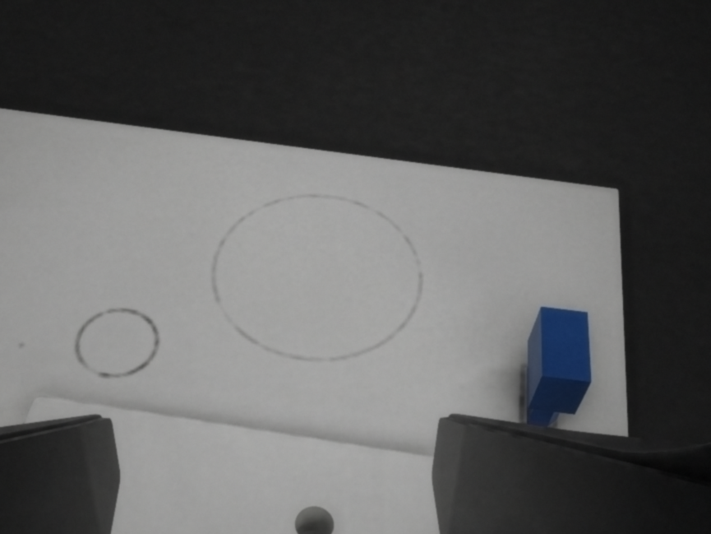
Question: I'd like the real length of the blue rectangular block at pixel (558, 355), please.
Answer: The length of the blue rectangular block at pixel (558, 355) is about 1.1 inches.

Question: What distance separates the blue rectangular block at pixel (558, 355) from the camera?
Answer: The blue rectangular block at pixel (558, 355) appears at a camera distance of 9.4 inches.

